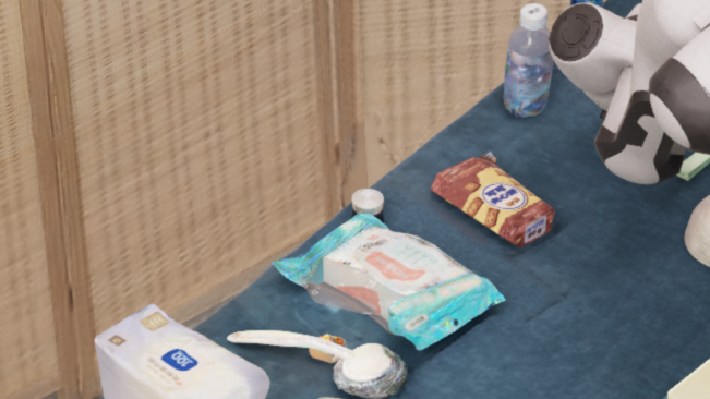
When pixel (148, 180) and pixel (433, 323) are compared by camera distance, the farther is pixel (148, 180).
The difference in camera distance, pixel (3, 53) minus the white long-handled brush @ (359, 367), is 2.3 ft.
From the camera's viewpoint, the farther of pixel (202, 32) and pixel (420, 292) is pixel (202, 32).
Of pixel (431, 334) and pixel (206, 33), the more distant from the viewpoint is pixel (206, 33).
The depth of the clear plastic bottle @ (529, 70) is 14.0 ft.
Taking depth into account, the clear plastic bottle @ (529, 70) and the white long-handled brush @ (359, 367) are 1.7 ft apart.
